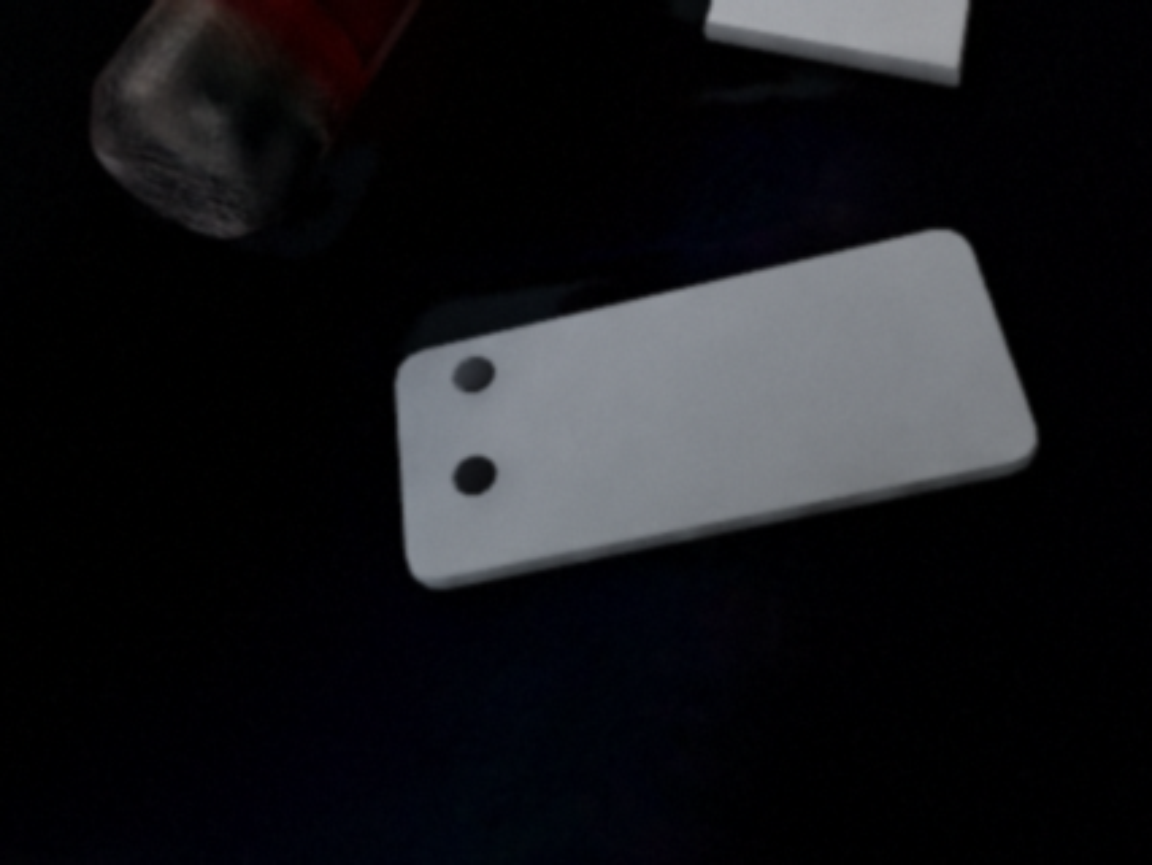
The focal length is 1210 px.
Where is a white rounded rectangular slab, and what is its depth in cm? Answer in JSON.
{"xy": [826, 371], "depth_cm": 32.1}
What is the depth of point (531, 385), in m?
0.328
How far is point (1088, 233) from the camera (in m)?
0.348
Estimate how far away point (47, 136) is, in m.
0.362
